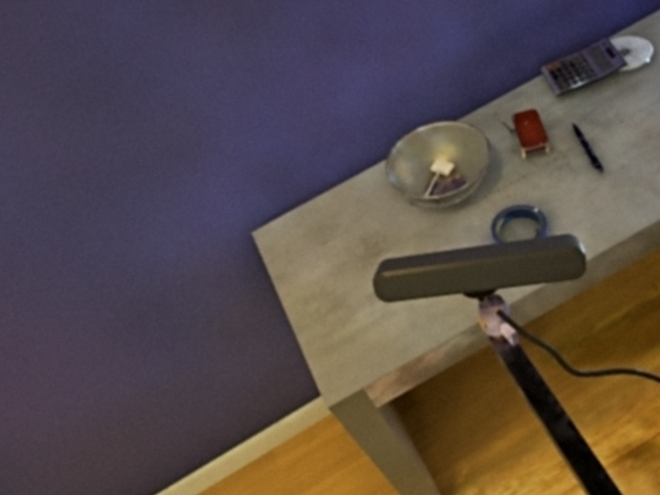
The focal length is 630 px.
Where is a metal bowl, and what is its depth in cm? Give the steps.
Pixel: (436, 136)
Edges: (385, 163), (487, 163)
Apparent size = 487 − 385 = 102 px
Physical size ≈ 19.4 cm
Distance from the camera = focal length × physical size ÷ apparent size = 630 × 19.4 ÷ 102 = 119.8 cm
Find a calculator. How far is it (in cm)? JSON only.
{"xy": [568, 68], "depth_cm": 129.2}
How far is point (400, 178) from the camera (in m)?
1.212
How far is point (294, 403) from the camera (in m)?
1.753
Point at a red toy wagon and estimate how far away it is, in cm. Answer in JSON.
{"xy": [524, 128], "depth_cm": 120.8}
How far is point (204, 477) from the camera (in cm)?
176.9
